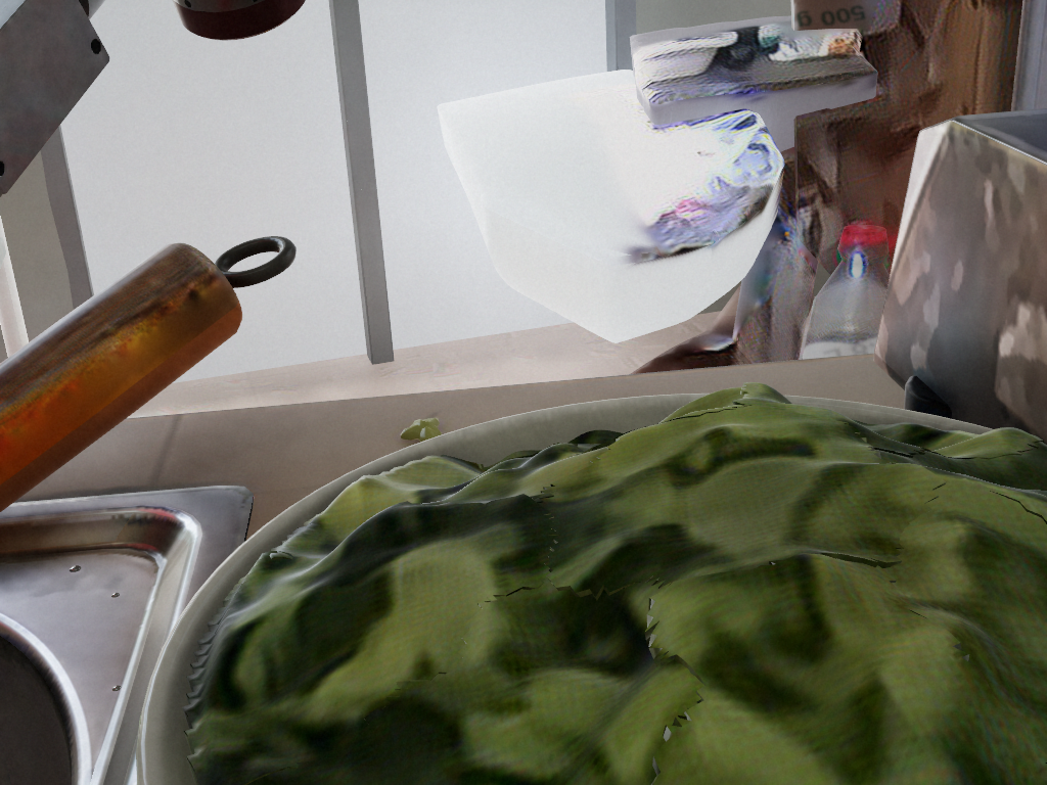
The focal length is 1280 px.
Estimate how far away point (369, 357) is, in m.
2.250
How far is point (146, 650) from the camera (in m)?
0.314
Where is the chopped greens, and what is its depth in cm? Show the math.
Position in the image: (618, 534)
Endpoints: (552, 515), (934, 474)
Size in pixels = sqrt((934 - 552)^2 + (515 - 474)^2) = 384 px
Real size ≈ 5.0 cm
Distance = focal length * real size / size in pixels = 1280 * 5.0 / 384 = 16.7 cm
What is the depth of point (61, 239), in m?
2.004
